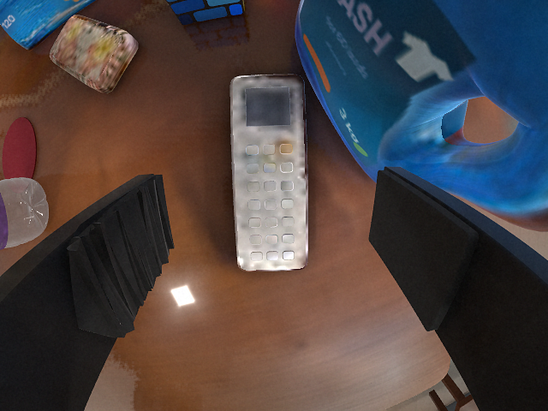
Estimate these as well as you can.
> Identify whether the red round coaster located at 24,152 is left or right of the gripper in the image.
Left for the red round coaster located at 24,152.
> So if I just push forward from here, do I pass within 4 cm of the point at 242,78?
no
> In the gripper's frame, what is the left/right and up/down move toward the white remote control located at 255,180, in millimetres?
Shift 9 mm left and 14 mm down.
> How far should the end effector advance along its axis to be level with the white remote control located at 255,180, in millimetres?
Looks like 80 mm.
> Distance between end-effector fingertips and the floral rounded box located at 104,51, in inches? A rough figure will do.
That's about 8 in.
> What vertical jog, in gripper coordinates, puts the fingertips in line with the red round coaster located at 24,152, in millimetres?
Move the gripper 22 mm up.
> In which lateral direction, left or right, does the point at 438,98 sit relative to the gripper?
Hmm, right.
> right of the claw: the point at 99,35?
no
